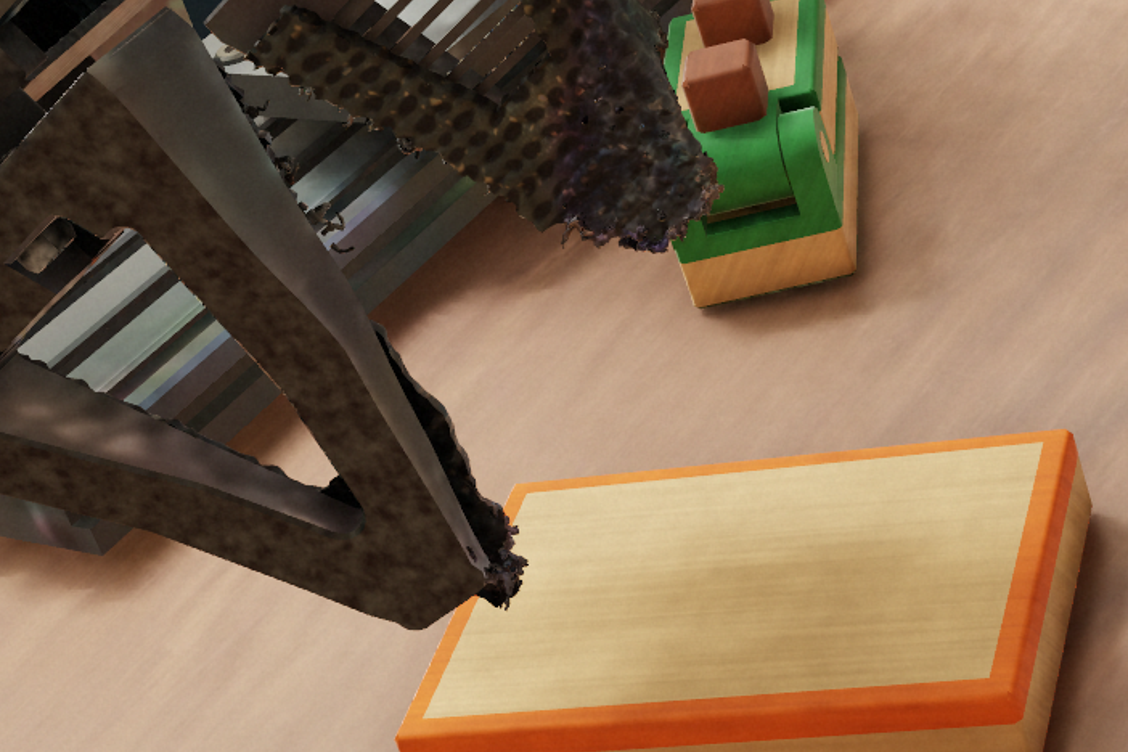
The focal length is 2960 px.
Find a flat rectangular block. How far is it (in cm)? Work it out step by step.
Pixel: (833, 675)
Edges: (440, 640), (1073, 602)
Size in pixels = sqrt((1073 - 440)**2 + (640 - 602)**2) = 634 px
True size ~ 9.8 cm
Depth = focal length * true size / size in pixels = 2960 * 9.8 / 634 = 45.8 cm
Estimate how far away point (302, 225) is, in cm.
34.3
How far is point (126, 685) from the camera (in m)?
0.50
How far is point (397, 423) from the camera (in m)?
0.35
